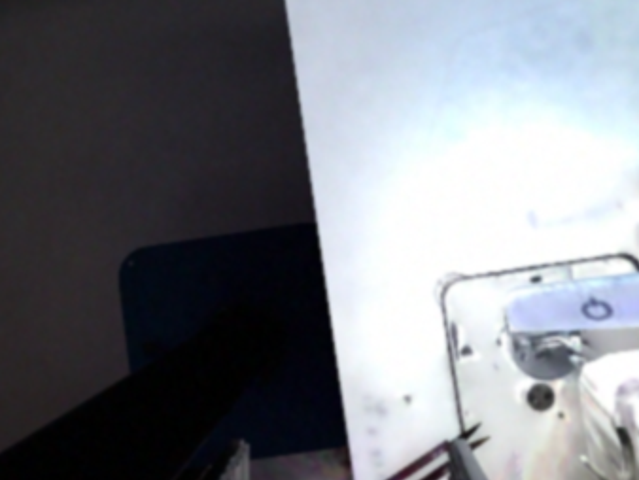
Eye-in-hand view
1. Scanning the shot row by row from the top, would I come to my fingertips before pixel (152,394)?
No.
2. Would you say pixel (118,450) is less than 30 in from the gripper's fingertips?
Yes.
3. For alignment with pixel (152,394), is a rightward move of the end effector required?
No.
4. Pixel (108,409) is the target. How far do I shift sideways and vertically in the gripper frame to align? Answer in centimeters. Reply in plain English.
To center pixel (108,409) on the tool axis, the gripper moves 28.5 cm left and 11.2 cm down.
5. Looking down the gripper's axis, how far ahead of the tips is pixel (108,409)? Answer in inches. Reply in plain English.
The approach-axis offset between the TCP and pixel (108,409) is 9.4 in.
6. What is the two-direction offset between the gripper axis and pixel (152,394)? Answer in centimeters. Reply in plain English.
The sideways and vertical offset from the gripper's axis to pixel (152,394) is 26.6 cm left and 12.0 cm down.
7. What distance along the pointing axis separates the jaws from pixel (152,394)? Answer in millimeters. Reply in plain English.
The axial distance from the jaws to pixel (152,394) is 287 mm.
